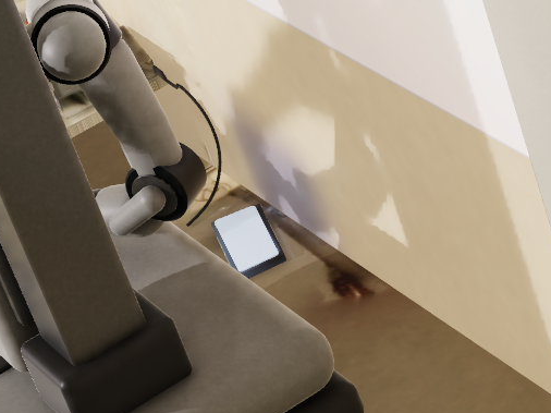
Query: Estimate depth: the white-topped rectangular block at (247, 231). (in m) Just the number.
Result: 3.69
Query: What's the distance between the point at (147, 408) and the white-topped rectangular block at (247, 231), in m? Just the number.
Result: 0.66
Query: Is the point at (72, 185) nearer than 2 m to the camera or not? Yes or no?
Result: no
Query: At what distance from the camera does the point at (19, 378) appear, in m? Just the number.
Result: 3.21
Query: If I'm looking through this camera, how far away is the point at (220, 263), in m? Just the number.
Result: 3.30
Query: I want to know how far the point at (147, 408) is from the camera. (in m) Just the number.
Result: 3.07
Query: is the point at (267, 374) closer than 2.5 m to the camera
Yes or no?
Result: no
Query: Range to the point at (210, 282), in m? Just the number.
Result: 3.25
